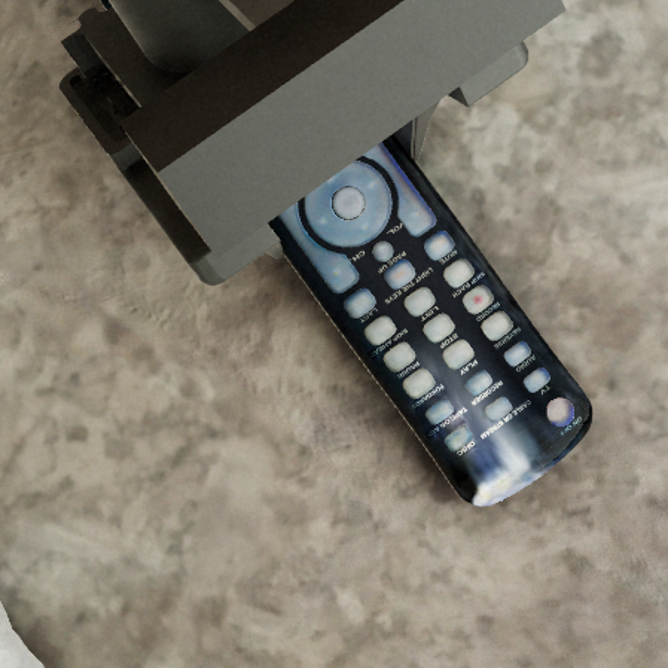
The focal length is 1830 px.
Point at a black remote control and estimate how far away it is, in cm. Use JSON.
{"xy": [482, 381], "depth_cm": 54.0}
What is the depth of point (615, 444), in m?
0.57
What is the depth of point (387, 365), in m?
0.54
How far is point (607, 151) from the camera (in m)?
0.58
